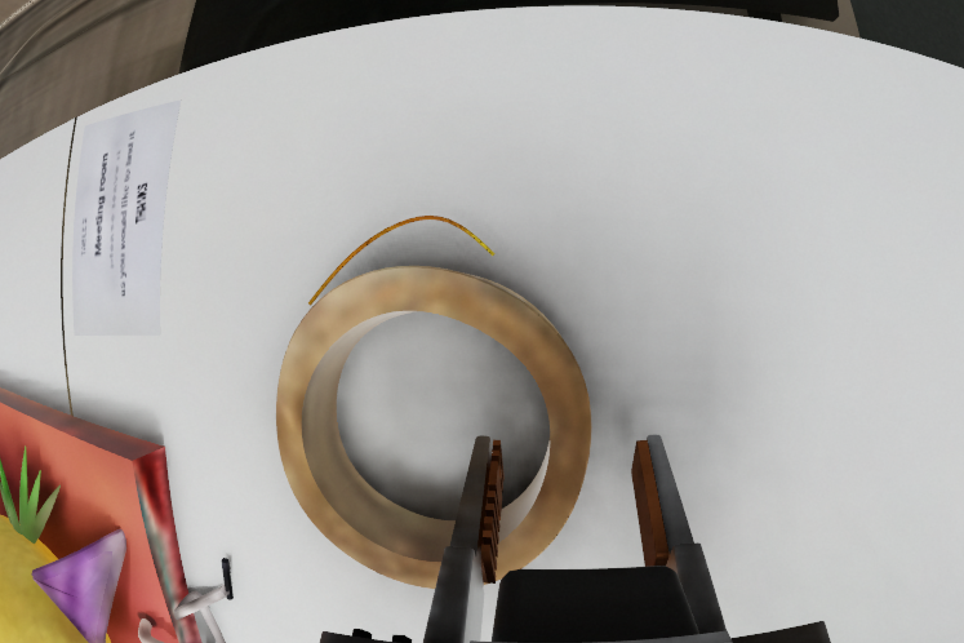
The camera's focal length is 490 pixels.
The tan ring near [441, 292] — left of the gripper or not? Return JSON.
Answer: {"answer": true}
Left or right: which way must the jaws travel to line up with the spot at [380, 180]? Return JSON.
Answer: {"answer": "left"}
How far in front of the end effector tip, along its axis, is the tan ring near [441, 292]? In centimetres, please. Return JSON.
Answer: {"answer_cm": 2.3}
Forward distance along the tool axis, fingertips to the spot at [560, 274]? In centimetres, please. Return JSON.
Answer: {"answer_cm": 4.8}
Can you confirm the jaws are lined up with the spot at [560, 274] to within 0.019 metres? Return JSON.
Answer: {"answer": false}
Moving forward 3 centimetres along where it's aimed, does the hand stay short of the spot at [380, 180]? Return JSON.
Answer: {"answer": true}
